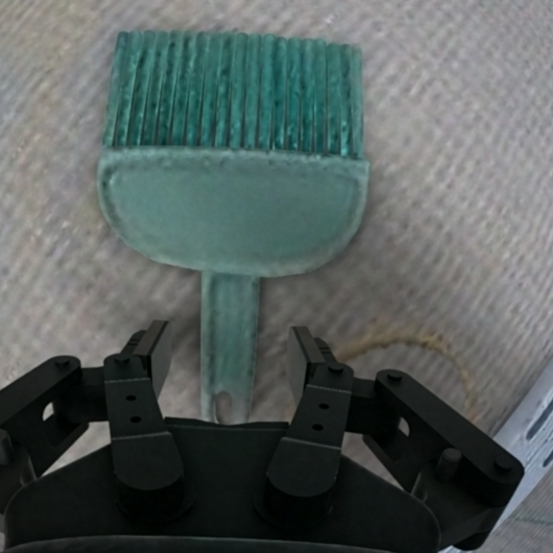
(1) Figure out whether point (27, 468) or point (316, 222) is nearer the camera.
A) point (316, 222)
B) point (27, 468)
Solution: B
(2) At what distance from the camera does the teal brush at pixel (180, 202) appear?
A) 296 millimetres
B) 576 millimetres
C) 1119 millimetres
D) 153 millimetres
Solution: D
(3) Who's farther from the camera here, point (448, 470) or point (110, 88)?
A) point (448, 470)
B) point (110, 88)
Solution: B
(4) If you measured straight from the teal brush at pixel (180, 202) to point (110, 88) with a ruler, what would you get?
A) 29 millimetres
B) 98 millimetres
C) 44 millimetres
D) 65 millimetres
Solution: D
(5) Quick one: depth of point (223, 34)?
A) 658 millimetres
B) 150 millimetres
C) 1380 millimetres
D) 314 millimetres
Solution: B
(6) is point (275, 525) further away than 40 millimetres from cam
A) Yes
B) No
Solution: A
